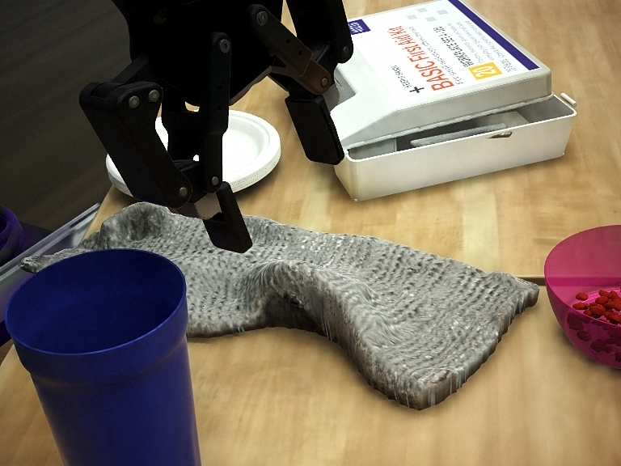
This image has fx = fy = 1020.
The camera is separated from the blue cup @ column 122, row 402 by 48.0 centimeters.
The estimated depth of the spot at column 525, row 454 from the camera is 58.8 centimeters.
For the spot at column 125, row 235 versus the spot at column 613, row 27, the deeper object is the spot at column 613, row 27.
The spot at column 323, row 86 lies at roughly 49.0 centimeters from the camera.
In this image, the depth of the spot at column 420, row 160 is roughly 83.9 centimeters.
The camera's distance to the spot at column 591, row 219 comes out to 79.4 centimeters.
Measured in 3D, the distance from the spot at column 525, row 454 to the blue cup @ column 122, row 402 is 24.4 centimeters.
